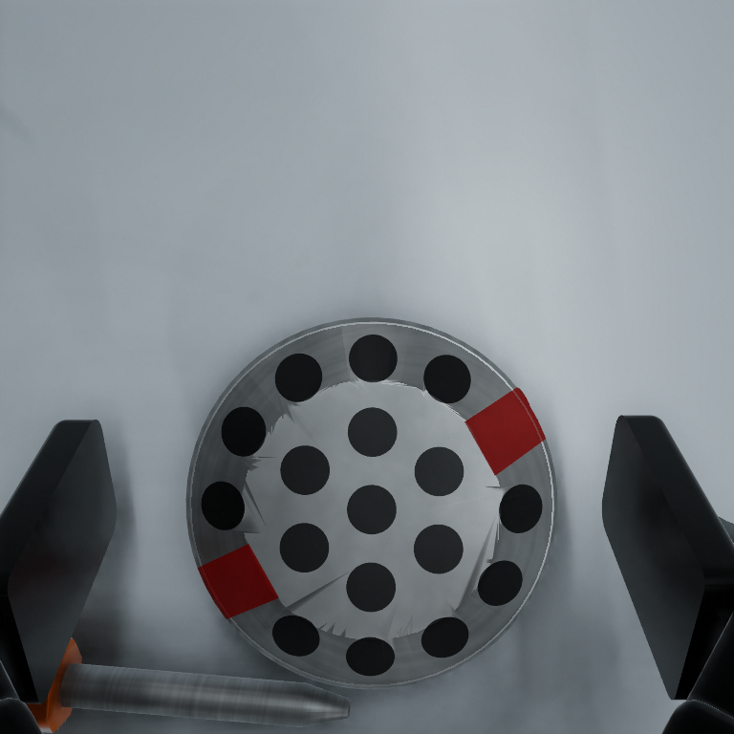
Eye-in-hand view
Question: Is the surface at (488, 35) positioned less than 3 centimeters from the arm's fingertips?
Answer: no

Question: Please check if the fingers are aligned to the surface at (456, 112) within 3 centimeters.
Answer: no

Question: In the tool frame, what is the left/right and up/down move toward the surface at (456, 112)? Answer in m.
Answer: right by 0.020 meters, then up by 0.043 meters

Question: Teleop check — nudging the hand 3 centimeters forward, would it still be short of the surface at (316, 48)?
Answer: yes

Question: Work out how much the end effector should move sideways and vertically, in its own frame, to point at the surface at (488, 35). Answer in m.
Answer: right by 0.026 meters, then up by 0.057 meters

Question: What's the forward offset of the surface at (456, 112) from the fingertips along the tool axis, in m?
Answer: 0.052 meters

